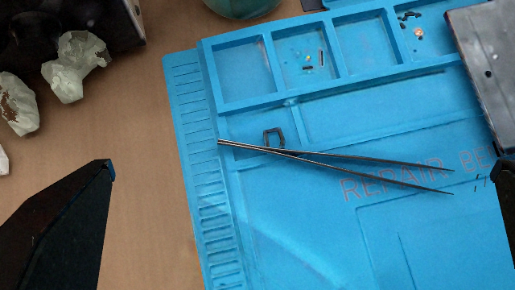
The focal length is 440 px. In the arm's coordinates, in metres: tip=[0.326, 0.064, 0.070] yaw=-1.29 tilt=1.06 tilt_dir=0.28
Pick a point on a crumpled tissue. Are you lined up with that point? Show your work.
Crumpled tissue: pixel (78, 53)
Spot straight below the gripper: (278, 233)
Gap right in the image: about -0.111 m
Gap up in the image: about 0.096 m
Image right, in the arm's axes = (cos(yaw), sin(yaw)) = (cos(-1.29), sin(-1.29)) = (0.277, -0.961)
Image up, in the arm's axes = (-sin(yaw), cos(yaw)) = (0.961, 0.277)
Move = gap right * image right + gap up * image up = -0.111 * (0.277, -0.961) + 0.096 * (0.961, 0.277) = (0.062, 0.133) m
New position = tip + move = (0.326, 0.064) + (0.062, 0.133) = (0.388, 0.197) m
Distance to move = sqrt(0.062^2 + 0.133^2) = 0.147 m
Lined up (within 0.02 m)? 0.147 >= 0.02, so no
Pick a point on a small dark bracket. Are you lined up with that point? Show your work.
Small dark bracket: pixel (265, 138)
Spot straight below the gripper: (278, 233)
Gap right in the image: about -0.007 m
Gap up in the image: about 0.054 m
Image right, in the arm's axes = (cos(yaw), sin(yaw)) = (cos(-1.29), sin(-1.29)) = (0.277, -0.961)
Image up, in the arm's axes = (-sin(yaw), cos(yaw)) = (0.961, 0.277)
Move = gap right * image right + gap up * image up = -0.007 * (0.277, -0.961) + 0.054 * (0.961, 0.277) = (0.050, 0.022) m
New position = tip + move = (0.326, 0.064) + (0.050, 0.022) = (0.376, 0.086) m
Distance to move = sqrt(0.050^2 + 0.022^2) = 0.055 m
Lined up (within 0.02 m)? 0.055 >= 0.02, so no
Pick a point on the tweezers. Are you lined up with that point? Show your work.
Tweezers: pixel (228, 143)
Spot straight below the gripper: (278, 233)
Gap right in the image: about -0.028 m
Gap up in the image: about 0.049 m
Image right, in the arm's axes = (cos(yaw), sin(yaw)) = (cos(-1.29), sin(-1.29)) = (0.277, -0.961)
Image up, in the arm's axes = (-sin(yaw), cos(yaw)) = (0.961, 0.277)
Move = gap right * image right + gap up * image up = -0.028 * (0.277, -0.961) + 0.049 * (0.961, 0.277) = (0.039, 0.040) m
New position = tip + move = (0.326, 0.064) + (0.039, 0.040) = (0.365, 0.104) m
Distance to move = sqrt(0.039^2 + 0.040^2) = 0.056 m
Lined up (within 0.02 m)? 0.056 >= 0.02, so no
